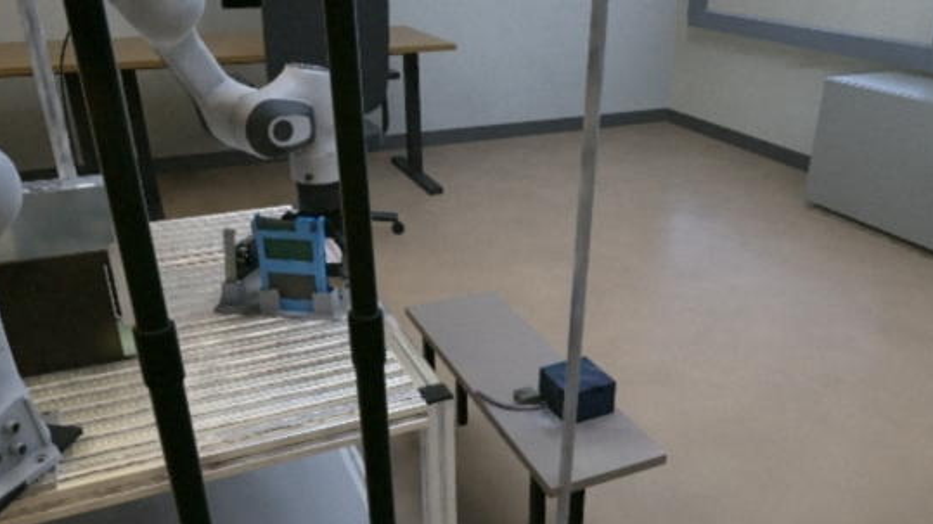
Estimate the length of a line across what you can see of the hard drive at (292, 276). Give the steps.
True span: about 15.8 cm
Edges: (289, 219), (294, 311)
Span in the image = sqrt((294 - 289)^2 + (311 - 219)^2) = 92 px
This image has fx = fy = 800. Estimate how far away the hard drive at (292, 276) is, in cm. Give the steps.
Distance = focal length * true span / span in the image = 800 * 15.8 / 92 = 137.4 cm
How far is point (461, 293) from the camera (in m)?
2.97
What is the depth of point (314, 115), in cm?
120.4
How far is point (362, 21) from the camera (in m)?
2.89
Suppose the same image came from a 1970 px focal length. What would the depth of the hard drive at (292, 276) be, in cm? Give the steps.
Distance = focal length * true span / span in the image = 1970 * 15.8 / 92 = 338.3 cm
